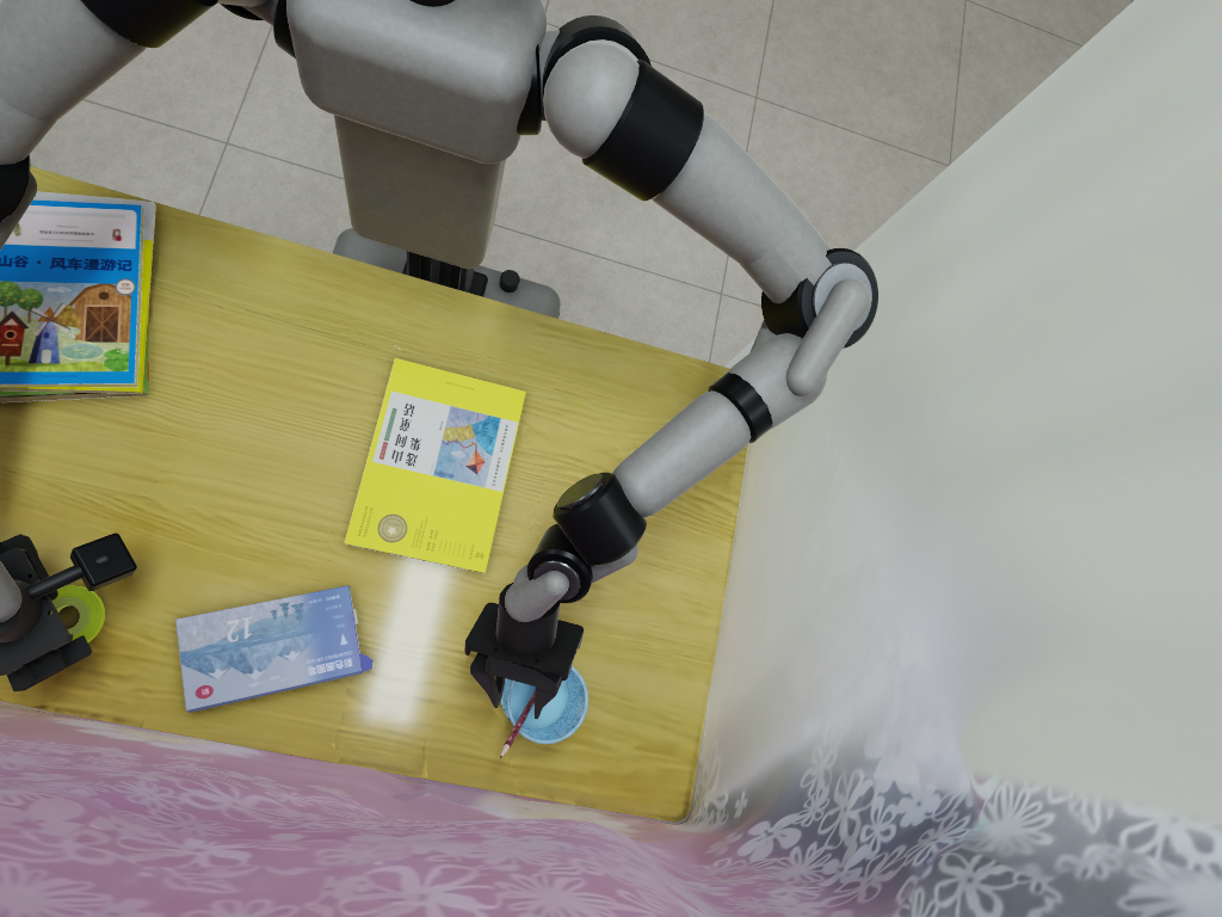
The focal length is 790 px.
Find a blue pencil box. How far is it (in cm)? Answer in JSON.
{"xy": [321, 621], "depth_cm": 91.0}
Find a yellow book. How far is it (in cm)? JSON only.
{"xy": [439, 420], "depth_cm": 99.8}
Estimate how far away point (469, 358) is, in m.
1.04
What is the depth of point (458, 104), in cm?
66.2
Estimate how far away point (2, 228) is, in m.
0.66
